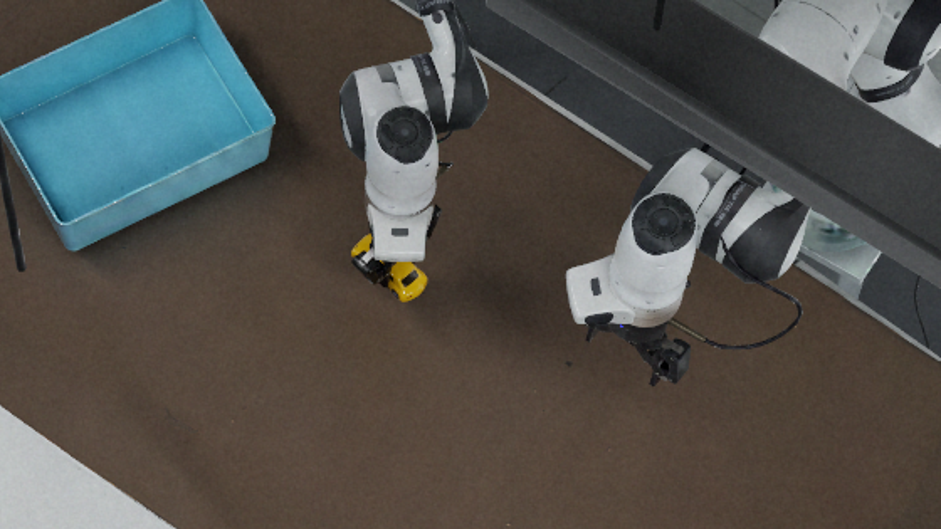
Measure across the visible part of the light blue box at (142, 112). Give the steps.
Physical size ≈ 33.2 cm
Opposite edges: (21, 171), (243, 65)
Apparent size = √((243 − 21)² + (171 − 65)²) = 246 px
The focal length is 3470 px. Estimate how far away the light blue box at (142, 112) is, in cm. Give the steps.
Distance from the camera = focal length × physical size / apparent size = 3470 × 33.2 / 246 = 468.3 cm
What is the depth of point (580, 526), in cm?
441.6
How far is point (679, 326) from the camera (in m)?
3.939
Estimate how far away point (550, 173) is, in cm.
464.0
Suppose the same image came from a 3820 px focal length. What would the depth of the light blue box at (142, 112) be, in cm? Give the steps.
Distance from the camera = focal length × physical size / apparent size = 3820 × 33.2 / 246 = 515.5 cm
